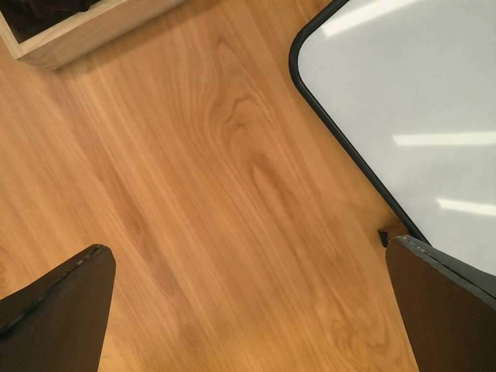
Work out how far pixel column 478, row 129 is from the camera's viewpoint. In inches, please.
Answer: About 9.7 in from the camera.
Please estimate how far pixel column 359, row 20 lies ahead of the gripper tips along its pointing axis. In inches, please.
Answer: 5.5 in forward.
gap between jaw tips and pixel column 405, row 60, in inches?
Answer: About 6.1 in straight-line.
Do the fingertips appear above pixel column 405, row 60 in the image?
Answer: No.
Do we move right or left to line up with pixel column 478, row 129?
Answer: Right, as far as I can tell.
